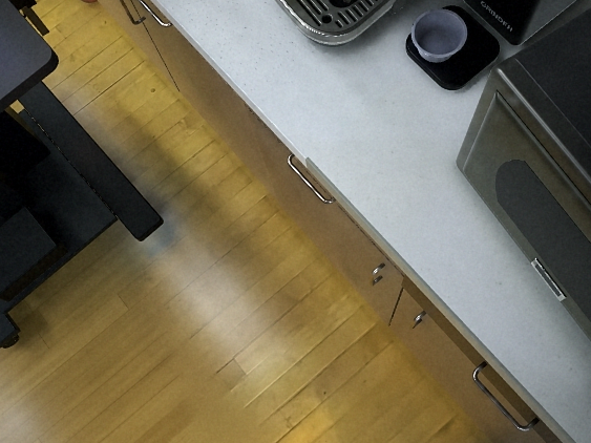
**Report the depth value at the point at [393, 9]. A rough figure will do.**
3 feet

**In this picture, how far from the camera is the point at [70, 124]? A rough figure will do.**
6 feet

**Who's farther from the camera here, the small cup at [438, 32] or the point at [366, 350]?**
the point at [366, 350]

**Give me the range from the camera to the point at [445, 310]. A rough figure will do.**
3 feet

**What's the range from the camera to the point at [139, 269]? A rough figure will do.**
6 feet

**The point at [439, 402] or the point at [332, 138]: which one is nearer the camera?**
the point at [332, 138]

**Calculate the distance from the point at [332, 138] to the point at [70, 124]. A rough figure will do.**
4 feet

